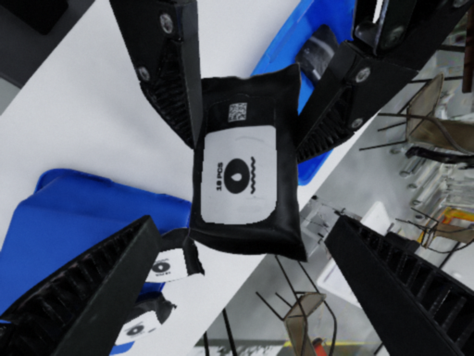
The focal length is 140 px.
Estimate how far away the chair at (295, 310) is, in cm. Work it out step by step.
Real size ≈ 51.5 cm
Edge pixels: (280, 320), (323, 293)
Apparent size = √((323 − 280)² + (320 − 293)²) = 51 px
Depth = focal length × real size ÷ apparent size = 140 × 51.5 ÷ 51 = 141.4 cm
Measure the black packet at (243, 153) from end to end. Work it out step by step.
Real size ≈ 13.4 cm
Edge pixels: (241, 78), (248, 254)
Apparent size = √((248 − 241)² + (254 − 78)²) = 176 px
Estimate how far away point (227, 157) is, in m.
0.093
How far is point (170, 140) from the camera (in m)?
0.259
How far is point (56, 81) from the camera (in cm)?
18.9
